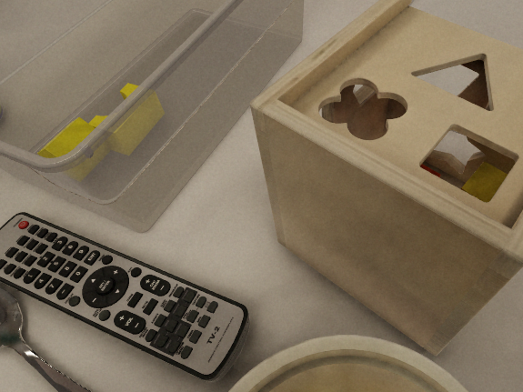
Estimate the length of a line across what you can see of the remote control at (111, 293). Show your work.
True size ≈ 5.1 cm
Endpoints: (95, 328), (129, 256)
Size in pixels = sqrt((129 - 95)^2 + (328 - 256)^2) = 80 px
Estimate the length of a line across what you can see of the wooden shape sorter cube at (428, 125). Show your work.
True size ≈ 18.3 cm
Endpoints: (322, 274), (492, 38)
Size in pixels = sqrt((492 - 322)^2 + (274 - 38)^2) = 291 px
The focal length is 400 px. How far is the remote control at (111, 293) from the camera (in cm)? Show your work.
Distance from the camera = focal length * true size / size in pixels = 400 * 5.1 / 80 = 25.5 cm
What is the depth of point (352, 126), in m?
0.285
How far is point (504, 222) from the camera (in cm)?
16.6
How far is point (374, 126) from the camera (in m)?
0.320
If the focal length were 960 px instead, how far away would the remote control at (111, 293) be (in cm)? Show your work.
Distance from the camera = focal length * true size / size in pixels = 960 * 5.1 / 80 = 61.2 cm
